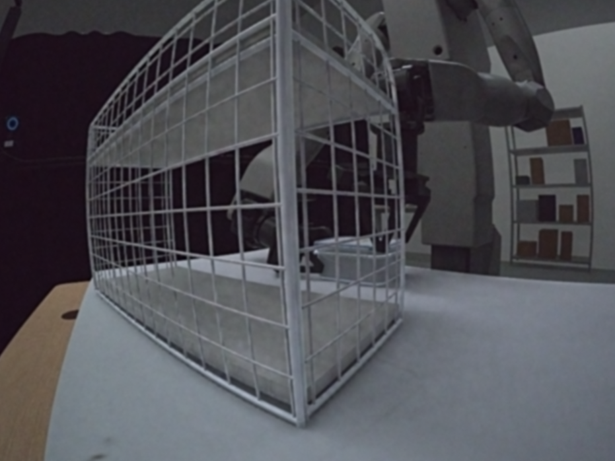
### The point at [30, 72] to the translucent food container located at [328, 269], how far?
153.1 cm

### Does the translucent food container located at [328, 269] or the point at [73, 181] sit farther from the camera?
the point at [73, 181]

### Give me the depth of the point at [30, 72].
72.8 cm

### Which is nearer in depth, the point at [271, 185] or the point at [318, 157]?
the point at [271, 185]

### Not the pixel distance, the real one: how far is the point at [506, 0] from the point at [293, 74]?
77.5 cm

### Pick the nearer of the point at [340, 107] and the point at [506, 0].
the point at [340, 107]

### Now find how far the point at [73, 181] is from the point at [340, 107].
125.5 cm

### The point at [293, 74] — depth?
16.4 cm

